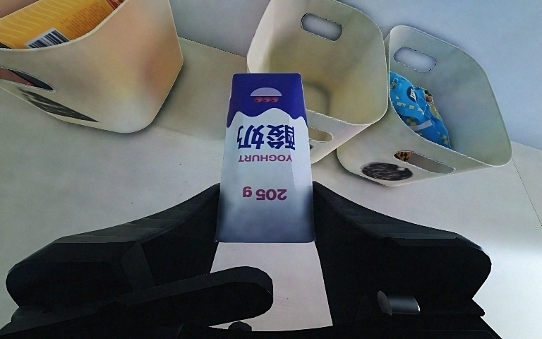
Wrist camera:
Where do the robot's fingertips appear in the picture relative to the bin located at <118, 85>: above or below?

below

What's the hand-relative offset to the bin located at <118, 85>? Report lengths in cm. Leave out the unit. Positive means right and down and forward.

(-18.3, -7.8, 12.9)

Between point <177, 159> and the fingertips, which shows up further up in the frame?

point <177, 159>

